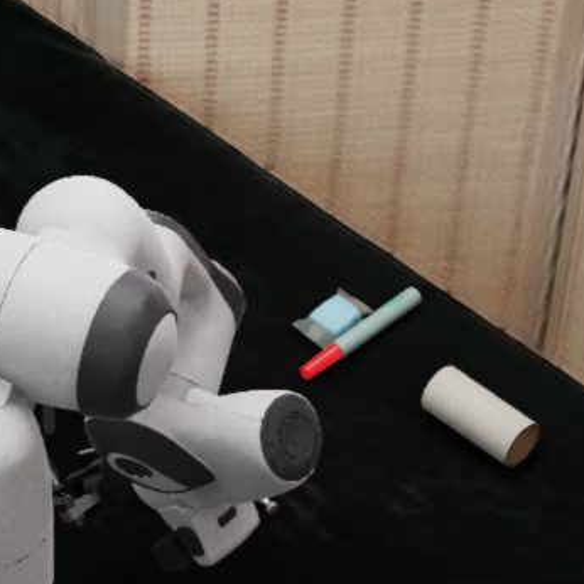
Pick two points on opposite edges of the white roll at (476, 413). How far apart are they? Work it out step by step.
Physical size ~ 11.0 cm
Edges: (429, 381), (531, 451)
Size in the image = sqrt((531 - 429)**2 + (451 - 381)**2) = 124 px
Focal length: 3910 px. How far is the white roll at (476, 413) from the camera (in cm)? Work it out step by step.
Depth = focal length * physical size / size in the image = 3910 * 11.0 / 124 = 346.9 cm
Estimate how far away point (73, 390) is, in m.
2.672
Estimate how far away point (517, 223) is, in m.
4.125
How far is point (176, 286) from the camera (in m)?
2.867
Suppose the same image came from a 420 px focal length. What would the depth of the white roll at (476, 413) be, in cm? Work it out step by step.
Depth = focal length * physical size / size in the image = 420 * 11.0 / 124 = 37.3 cm
